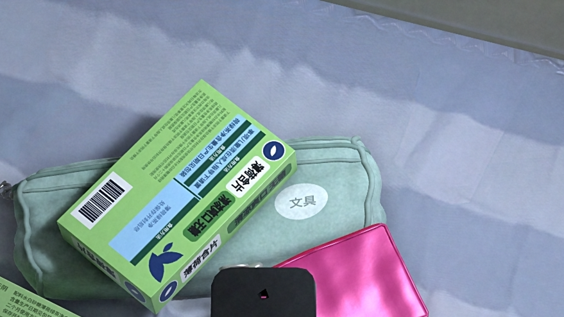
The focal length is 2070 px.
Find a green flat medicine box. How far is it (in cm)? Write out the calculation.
Position in the image: (145, 244)
Edge pixels: (102, 271), (252, 118)
Size in pixels = √((252 − 102)² + (271 − 118)²) = 214 px
True size ≈ 12.6 cm
Distance = focal length × true size ÷ size in pixels = 2070 × 12.6 ÷ 214 = 121.9 cm
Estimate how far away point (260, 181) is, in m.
1.19
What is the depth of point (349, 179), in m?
1.22
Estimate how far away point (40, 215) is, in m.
1.22
